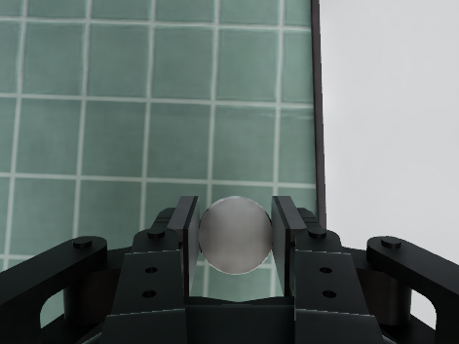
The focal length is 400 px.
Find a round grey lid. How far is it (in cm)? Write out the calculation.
Location: (226, 242)
Edges: (235, 195), (235, 274)
Span in the image = 274 - 195 = 79 px
Physical span ≈ 3.0 cm
Depth = focal length × physical span / span in the image = 400 × 3.0 / 79 = 15.2 cm
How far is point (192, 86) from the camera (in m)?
0.236
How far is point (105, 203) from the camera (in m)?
0.231
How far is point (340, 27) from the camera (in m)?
0.234
